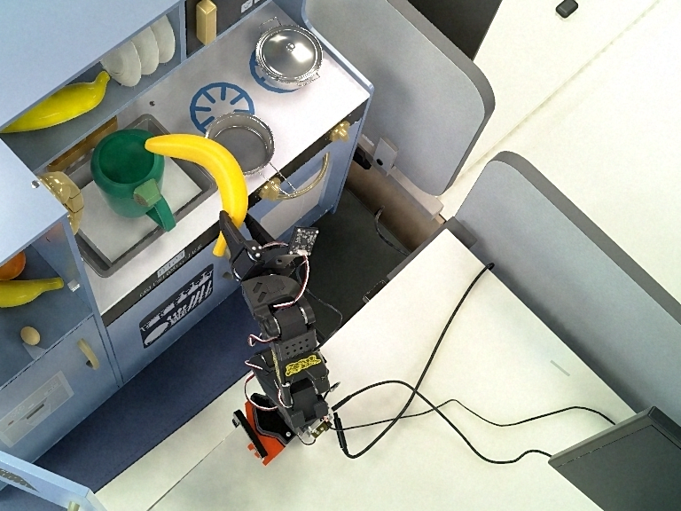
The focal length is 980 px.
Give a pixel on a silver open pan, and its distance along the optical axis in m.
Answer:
(246, 142), 1.424 m

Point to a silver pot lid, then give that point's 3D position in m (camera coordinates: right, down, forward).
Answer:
(292, 63), at (-0.071, -0.281, 1.435)

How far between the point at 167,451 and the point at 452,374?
0.544 metres

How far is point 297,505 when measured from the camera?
1.405 meters

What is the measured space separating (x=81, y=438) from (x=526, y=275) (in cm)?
81.3

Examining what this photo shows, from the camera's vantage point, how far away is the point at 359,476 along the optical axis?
1.431 m

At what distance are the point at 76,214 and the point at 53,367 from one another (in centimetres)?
28.2

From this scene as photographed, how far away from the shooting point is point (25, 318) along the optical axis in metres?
1.266

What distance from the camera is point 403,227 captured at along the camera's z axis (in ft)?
6.588

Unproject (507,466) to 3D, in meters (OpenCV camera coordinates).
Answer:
(0.250, 0.315, 1.465)

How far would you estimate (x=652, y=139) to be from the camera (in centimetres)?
205.5

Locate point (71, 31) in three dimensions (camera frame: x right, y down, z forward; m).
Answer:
(-0.290, -0.241, 1.055)

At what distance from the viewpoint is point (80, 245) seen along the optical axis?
54.52 inches

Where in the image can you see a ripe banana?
(223, 168)

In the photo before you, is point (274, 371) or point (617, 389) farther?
point (617, 389)

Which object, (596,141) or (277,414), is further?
(596,141)

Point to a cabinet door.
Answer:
[67, 382]

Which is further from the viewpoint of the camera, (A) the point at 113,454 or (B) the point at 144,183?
(A) the point at 113,454

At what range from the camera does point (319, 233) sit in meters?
1.895

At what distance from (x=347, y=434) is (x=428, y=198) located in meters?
0.570

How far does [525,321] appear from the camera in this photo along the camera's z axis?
5.086ft
